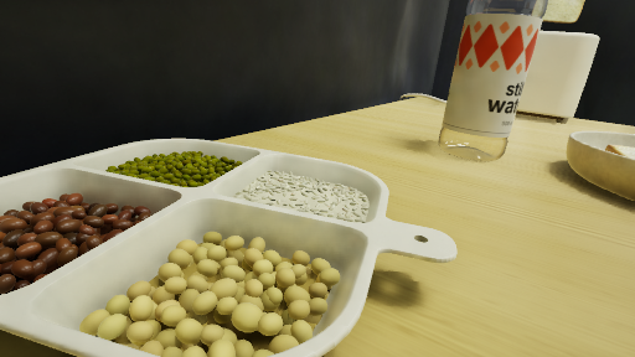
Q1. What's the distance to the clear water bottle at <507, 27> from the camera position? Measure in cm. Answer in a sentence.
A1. The estimated depth of the clear water bottle at <507, 27> from the camera is 29.5cm.

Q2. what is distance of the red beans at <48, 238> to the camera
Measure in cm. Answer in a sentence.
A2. From where the picture was taken, the red beans at <48, 238> is about 12.1cm away.

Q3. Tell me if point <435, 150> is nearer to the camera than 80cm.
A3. Yes

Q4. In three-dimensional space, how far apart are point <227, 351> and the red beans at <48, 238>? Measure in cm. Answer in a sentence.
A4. Measured point to point, point <227, 351> and the red beans at <48, 238> are 8.2cm apart.

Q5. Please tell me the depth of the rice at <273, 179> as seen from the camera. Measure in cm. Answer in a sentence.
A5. From the lens, the rice at <273, 179> is about 20.3cm away.

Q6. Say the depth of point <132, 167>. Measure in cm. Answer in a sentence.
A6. The camera sees point <132, 167> at a depth of 18.9cm.

